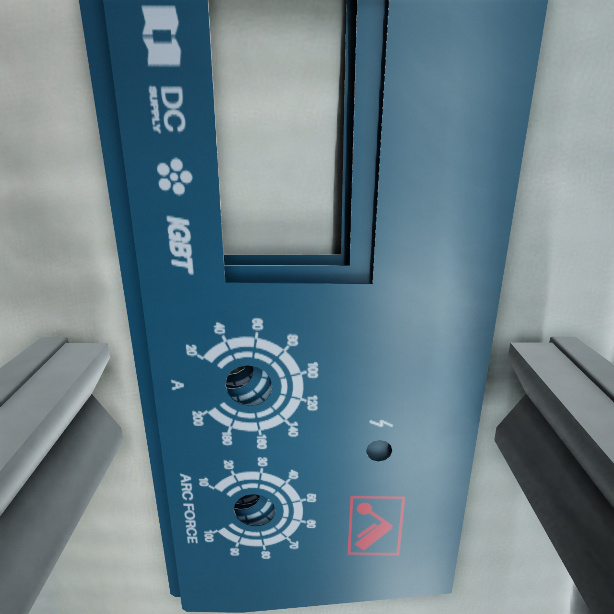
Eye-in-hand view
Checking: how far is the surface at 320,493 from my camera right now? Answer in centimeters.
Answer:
about 10.4 cm
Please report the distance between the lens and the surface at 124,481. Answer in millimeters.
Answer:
about 115 mm
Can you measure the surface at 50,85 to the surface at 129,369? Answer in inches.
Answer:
about 2.2 in
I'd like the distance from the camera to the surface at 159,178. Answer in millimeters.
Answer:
about 80 mm
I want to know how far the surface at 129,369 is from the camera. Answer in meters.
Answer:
about 0.107 m
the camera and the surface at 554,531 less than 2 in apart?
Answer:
no
